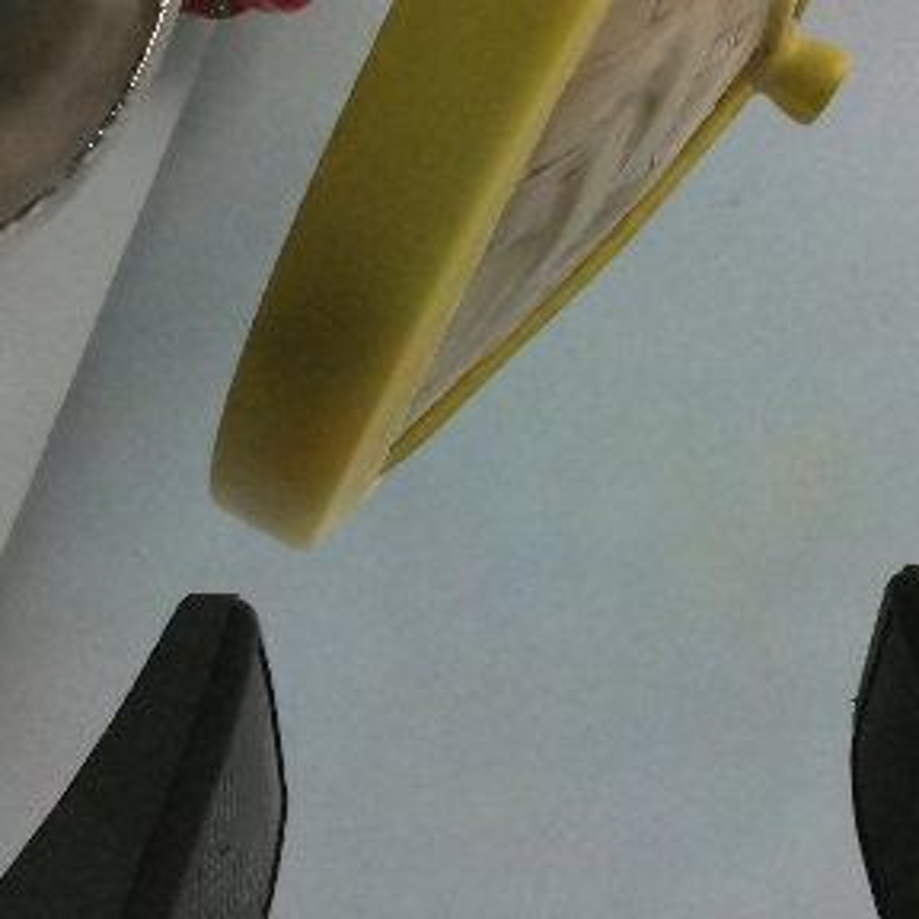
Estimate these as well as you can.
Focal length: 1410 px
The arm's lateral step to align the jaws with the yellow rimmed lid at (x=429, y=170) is 0.5 inches to the left.
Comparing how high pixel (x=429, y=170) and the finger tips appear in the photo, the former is higher.
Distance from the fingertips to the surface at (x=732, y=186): 16.3 inches.
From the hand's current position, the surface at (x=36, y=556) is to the left.
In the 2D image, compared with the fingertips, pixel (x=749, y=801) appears lower.
